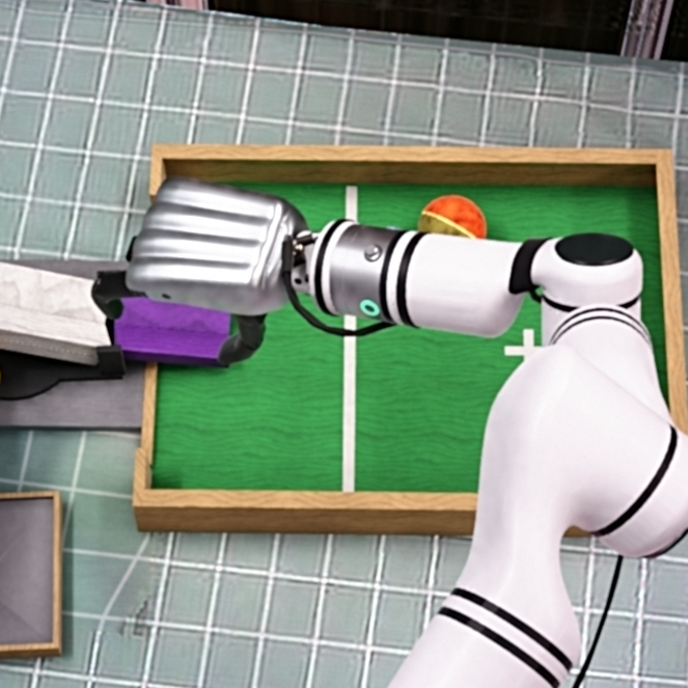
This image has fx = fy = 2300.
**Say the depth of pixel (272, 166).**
1.79 m

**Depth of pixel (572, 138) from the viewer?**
1.84 m

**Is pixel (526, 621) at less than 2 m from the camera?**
yes

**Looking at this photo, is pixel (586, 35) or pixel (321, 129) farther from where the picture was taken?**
pixel (586, 35)

